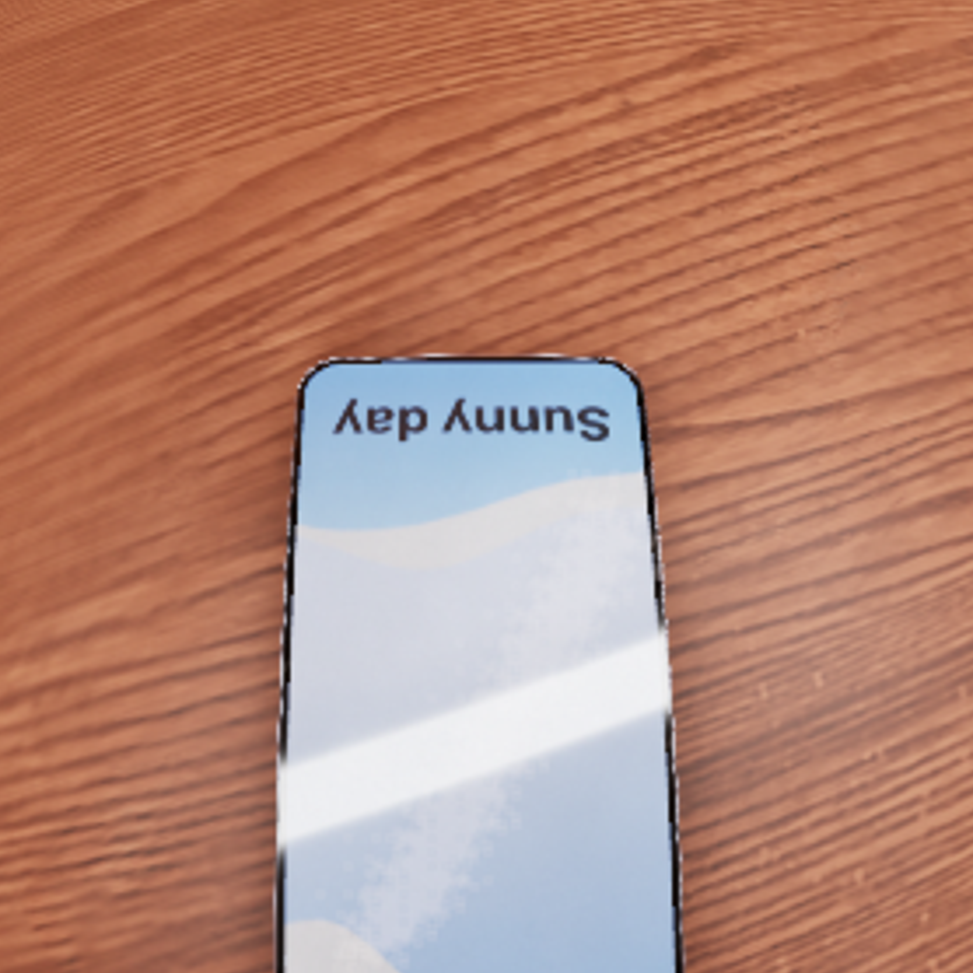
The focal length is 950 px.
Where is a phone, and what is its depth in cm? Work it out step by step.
Position in the image: (442, 572)
Edges: (277, 745), (675, 745)
Size in pixels = 675 - 277 = 398 px
True size ~ 7.6 cm
Depth = focal length * true size / size in pixels = 950 * 7.6 / 398 = 18.1 cm
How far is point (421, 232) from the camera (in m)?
0.230
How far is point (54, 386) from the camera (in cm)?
21.7
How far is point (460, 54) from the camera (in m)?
0.254
